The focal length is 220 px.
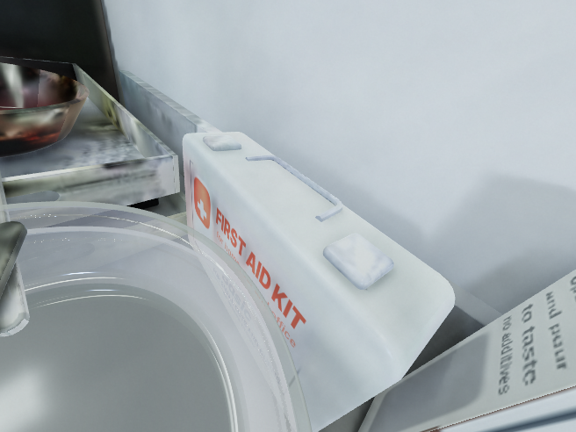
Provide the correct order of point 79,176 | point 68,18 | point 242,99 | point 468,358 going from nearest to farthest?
point 468,358, point 79,176, point 242,99, point 68,18

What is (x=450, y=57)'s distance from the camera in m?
0.114

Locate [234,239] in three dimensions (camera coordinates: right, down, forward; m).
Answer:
(-0.036, 0.015, 0.139)

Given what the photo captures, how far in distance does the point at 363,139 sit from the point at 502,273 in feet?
0.352

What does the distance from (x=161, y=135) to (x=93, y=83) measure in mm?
121

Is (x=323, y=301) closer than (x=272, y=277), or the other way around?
(x=323, y=301)

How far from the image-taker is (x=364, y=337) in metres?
0.076

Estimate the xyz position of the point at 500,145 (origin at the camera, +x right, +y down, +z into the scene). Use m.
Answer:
(0.098, -0.033, 0.112)

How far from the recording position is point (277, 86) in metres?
0.188

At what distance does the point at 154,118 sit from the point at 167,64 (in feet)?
0.292

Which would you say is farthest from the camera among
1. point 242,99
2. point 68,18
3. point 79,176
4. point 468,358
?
point 68,18

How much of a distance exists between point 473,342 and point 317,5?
0.692 feet

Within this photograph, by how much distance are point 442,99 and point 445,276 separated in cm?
10.2

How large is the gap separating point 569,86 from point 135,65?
1.820 ft

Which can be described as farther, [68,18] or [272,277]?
[68,18]

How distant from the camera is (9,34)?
34.5cm

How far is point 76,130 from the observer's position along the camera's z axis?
0.281 metres

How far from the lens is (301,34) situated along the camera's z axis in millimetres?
160

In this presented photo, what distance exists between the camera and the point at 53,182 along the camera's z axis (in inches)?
6.03

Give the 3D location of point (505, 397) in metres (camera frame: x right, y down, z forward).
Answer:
(0.064, 0.054, 0.071)

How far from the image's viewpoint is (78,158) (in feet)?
0.774

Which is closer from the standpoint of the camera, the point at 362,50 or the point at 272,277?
the point at 272,277

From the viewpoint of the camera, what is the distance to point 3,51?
34.9 centimetres
